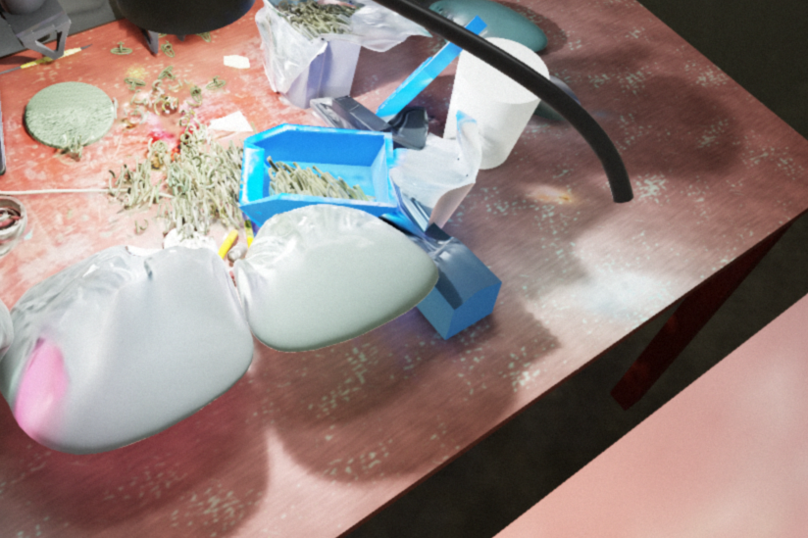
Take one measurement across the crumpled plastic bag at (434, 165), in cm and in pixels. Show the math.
True span ≈ 14.5 cm
Opposite edges: (401, 211), (471, 116)
Span in pixels = √((471 − 401)² + (211 − 116)²) = 118 px
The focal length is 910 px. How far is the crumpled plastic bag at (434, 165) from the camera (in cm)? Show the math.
Depth = focal length × true span ÷ span in pixels = 910 × 14.5 ÷ 118 = 111.8 cm
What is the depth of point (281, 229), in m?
1.002
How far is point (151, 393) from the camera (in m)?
0.869
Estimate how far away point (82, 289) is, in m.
0.920
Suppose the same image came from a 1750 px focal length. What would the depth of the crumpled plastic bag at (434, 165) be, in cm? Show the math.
Depth = focal length × true span ÷ span in pixels = 1750 × 14.5 ÷ 118 = 215.0 cm
